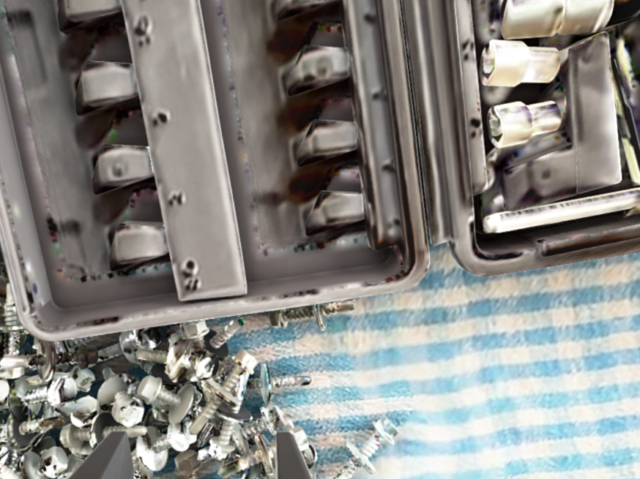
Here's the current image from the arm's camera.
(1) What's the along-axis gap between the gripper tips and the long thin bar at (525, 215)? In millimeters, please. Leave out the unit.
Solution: 66
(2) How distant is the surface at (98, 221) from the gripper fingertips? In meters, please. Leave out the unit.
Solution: 0.084
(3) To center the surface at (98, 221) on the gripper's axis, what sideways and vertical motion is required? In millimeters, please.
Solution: left: 40 and up: 15
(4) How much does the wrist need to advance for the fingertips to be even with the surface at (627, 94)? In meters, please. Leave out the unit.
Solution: 0.083
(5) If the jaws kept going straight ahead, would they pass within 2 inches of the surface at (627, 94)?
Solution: No.
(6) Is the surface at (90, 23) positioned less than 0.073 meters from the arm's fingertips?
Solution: No.
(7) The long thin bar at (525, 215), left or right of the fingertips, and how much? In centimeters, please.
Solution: right: 9.0
